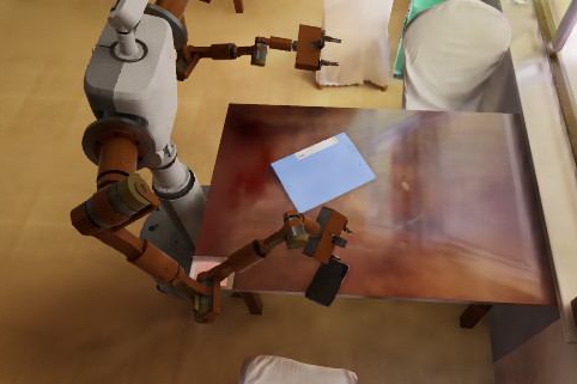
What does the blue folder at pixel 308,174 measure across (metres)?
Answer:
0.31
